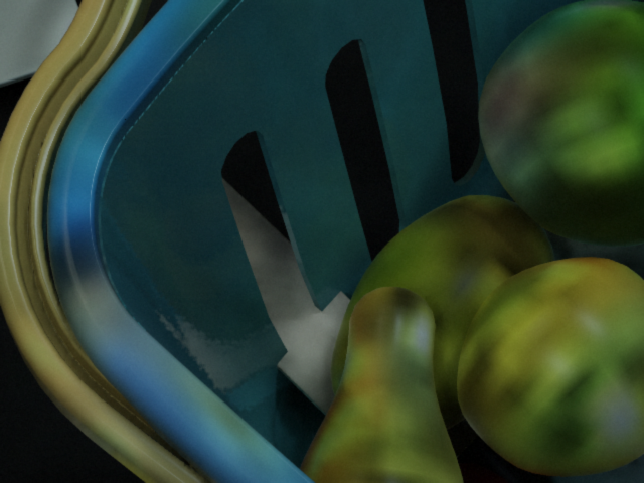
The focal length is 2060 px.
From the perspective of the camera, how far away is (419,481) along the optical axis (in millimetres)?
413

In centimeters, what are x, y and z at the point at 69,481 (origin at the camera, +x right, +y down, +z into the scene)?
(-5.9, 5.6, 48.0)

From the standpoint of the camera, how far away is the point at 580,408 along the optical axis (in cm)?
42.5

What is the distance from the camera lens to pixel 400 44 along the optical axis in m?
0.441

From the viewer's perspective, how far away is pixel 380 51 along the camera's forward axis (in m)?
0.436

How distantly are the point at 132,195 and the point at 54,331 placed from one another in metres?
0.033

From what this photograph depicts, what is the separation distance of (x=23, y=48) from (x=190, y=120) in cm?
12.8

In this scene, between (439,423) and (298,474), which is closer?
(298,474)

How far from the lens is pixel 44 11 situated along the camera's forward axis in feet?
1.675

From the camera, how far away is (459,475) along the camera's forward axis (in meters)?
0.424

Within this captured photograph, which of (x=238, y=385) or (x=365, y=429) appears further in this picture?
(x=238, y=385)

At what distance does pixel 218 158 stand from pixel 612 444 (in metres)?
0.103

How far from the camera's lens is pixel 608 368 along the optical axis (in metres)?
0.424

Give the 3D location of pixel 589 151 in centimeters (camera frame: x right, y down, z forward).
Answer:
(5.7, -1.9, 43.8)

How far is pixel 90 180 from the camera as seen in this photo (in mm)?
366

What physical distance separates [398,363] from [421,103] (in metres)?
0.065

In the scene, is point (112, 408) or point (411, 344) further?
point (411, 344)
